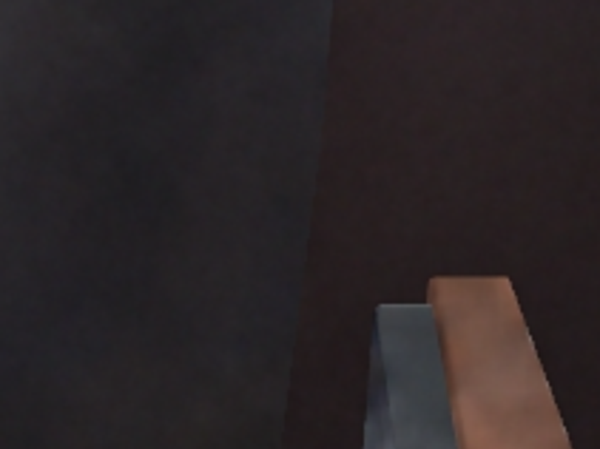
How far away does point (462,373) sit from the point where this was shot? (Unit: cm)
About 8.6 centimeters
Find the depth of point (209,137). (Unit: cm)
About 8.0 centimeters
camera to point (55,285) distance pls
(Unit: cm)
About 8.5 centimeters
I need the actual distance from point (69,1) to point (462,373), not the on-screen one. (Unit: cm)
About 2.7 centimeters
How far back from the lens is point (137,248)? (Unit: cm)
About 8.4 centimeters
how far is point (63,197) from point (55,285) in real life
(Unit: cm)
About 0.5 centimeters
Estimate the distance between the camera and point (129,100). (Unit: cm)
About 7.9 centimeters
